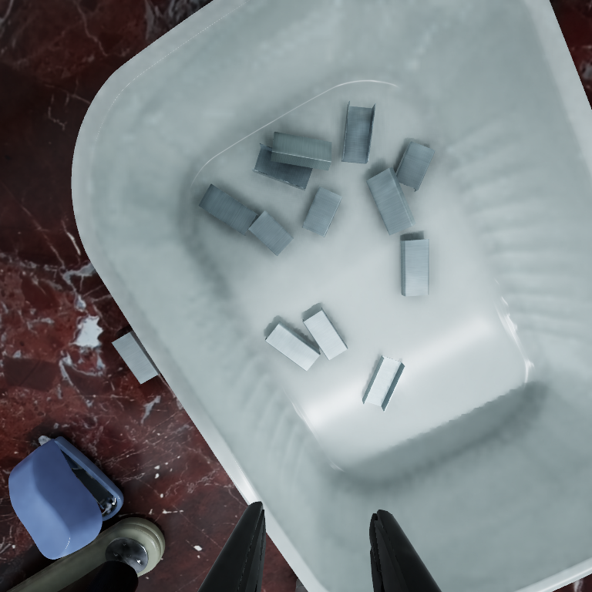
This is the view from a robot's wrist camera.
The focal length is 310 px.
Relative to the gripper's current aim, how far over and up or down is pixel 280,108? Reply in plain English.

Roughly 2 centimetres left and 13 centimetres up.

Relative to the gripper's current aim, how far over and up or down is pixel 49,40? Reply in plain English.

Roughly 13 centimetres left and 17 centimetres up.

Does the blue small stapler at 55,475 appear on the right-hand side relative to the gripper? Reply YES or NO.

NO

What is the projected distance from the fingertips to the blue small stapler at 55,475 along the approach direction? Reply in plain English.

7 centimetres or so.

fingertips to the grey staples at 381,392, forward component along the gripper's pointing direction only? Reply in plain English.

Close to 9 centimetres.

In this image, is pixel 124,383 less than 20 centimetres from the tips of the fingers? Reply YES or NO.

YES

State the lateral offset of the grey staples at 381,392 with respect to the gripper tips. Reply in plain English.

I'd say 4 centimetres right.

how far forward must the claw go to be level with pixel 49,40
Reply in plain English.

Something like 11 centimetres.

